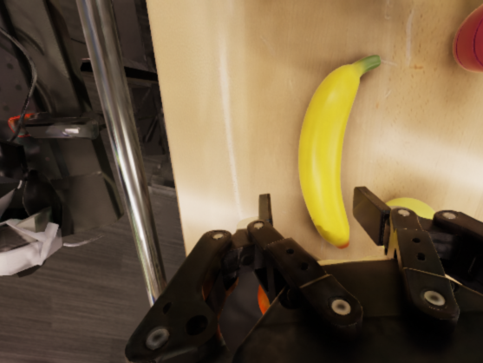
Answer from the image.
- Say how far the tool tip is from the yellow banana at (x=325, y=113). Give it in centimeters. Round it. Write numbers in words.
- Seven centimetres
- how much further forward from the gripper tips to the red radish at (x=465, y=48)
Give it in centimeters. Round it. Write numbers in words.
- Five centimetres
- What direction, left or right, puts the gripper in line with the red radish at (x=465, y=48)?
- Right
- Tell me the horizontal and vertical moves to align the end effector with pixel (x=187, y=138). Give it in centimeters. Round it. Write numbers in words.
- Left ten centimetres, up three centimetres
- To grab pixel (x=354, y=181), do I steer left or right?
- Right
